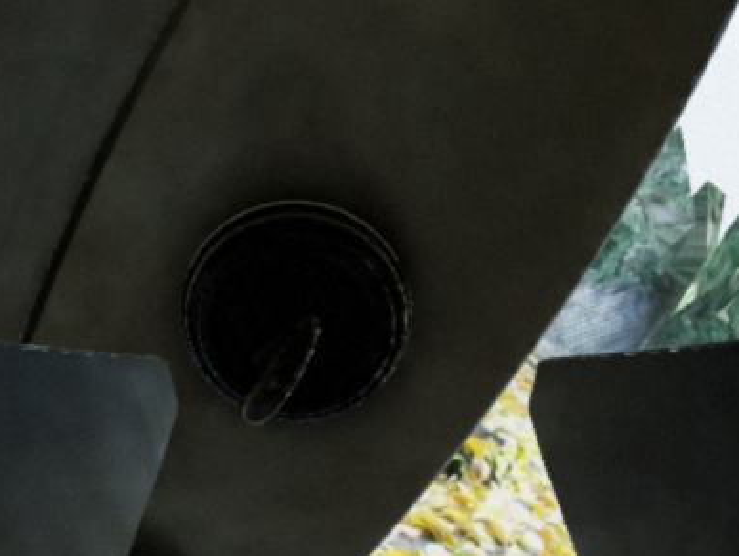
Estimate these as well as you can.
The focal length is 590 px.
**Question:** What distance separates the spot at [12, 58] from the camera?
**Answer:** About 13.1 centimeters.

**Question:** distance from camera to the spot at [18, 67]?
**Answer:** About 13.2 centimeters.

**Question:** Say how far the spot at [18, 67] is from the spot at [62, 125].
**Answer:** About 2.1 centimeters.

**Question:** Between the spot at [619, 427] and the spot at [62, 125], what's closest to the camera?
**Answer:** The spot at [619, 427].

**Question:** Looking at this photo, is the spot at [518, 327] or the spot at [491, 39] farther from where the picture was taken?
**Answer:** The spot at [518, 327].

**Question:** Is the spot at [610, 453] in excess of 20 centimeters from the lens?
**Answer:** No.

